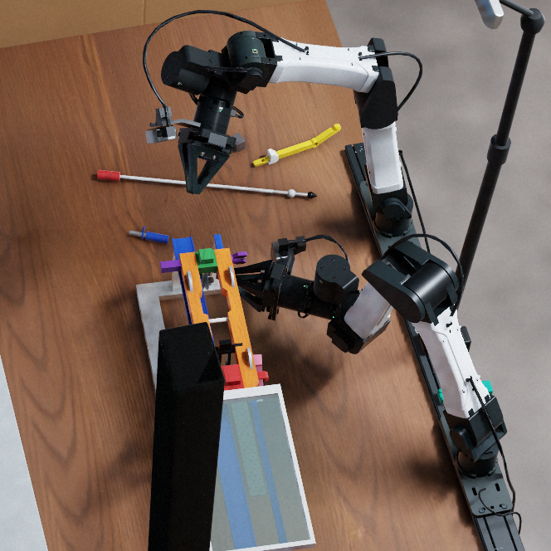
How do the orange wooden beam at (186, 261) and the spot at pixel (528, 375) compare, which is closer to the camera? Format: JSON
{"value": "orange wooden beam at (186, 261)"}
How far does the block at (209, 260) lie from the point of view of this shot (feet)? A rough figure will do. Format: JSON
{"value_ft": 14}
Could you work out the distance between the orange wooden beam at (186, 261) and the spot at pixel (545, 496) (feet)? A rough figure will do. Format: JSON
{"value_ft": 4}
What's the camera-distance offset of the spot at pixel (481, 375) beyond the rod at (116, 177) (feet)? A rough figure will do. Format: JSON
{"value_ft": 2}
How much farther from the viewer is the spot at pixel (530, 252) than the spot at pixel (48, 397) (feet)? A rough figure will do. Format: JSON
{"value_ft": 4}
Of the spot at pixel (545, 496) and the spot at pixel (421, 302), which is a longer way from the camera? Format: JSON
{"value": "spot at pixel (545, 496)"}
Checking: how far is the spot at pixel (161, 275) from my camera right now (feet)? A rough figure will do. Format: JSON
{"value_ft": 15}
